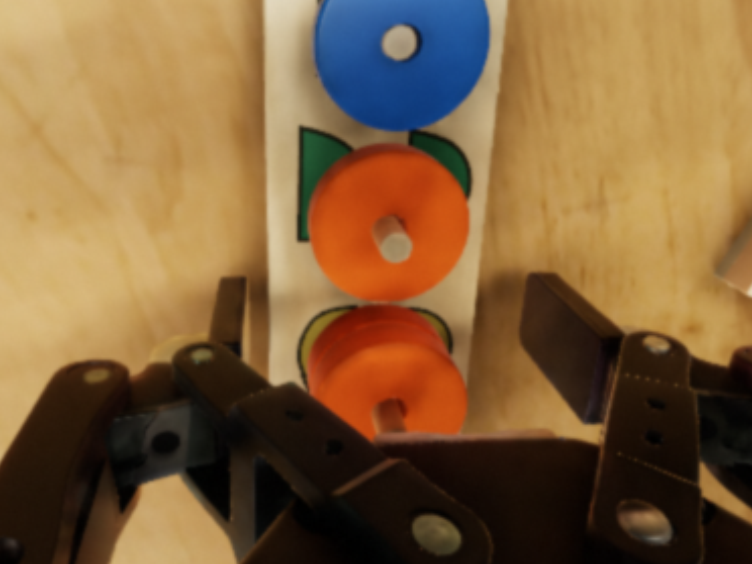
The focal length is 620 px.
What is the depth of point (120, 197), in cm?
15.6
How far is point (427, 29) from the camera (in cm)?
12.5
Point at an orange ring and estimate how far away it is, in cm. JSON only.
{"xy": [445, 233], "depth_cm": 14.1}
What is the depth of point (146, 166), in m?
0.15
